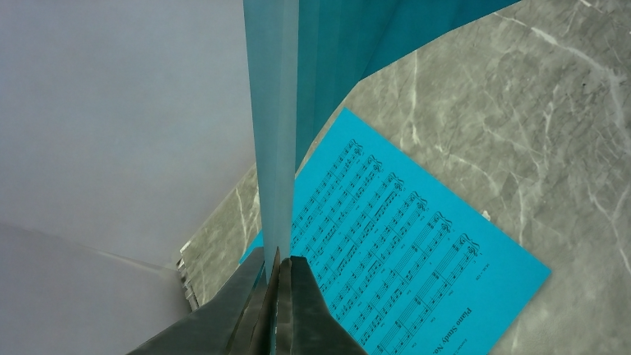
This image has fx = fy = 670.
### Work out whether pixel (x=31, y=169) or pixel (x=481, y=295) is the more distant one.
pixel (x=31, y=169)

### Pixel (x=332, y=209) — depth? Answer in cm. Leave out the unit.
67.3

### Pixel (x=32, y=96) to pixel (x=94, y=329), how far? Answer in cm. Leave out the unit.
24.7

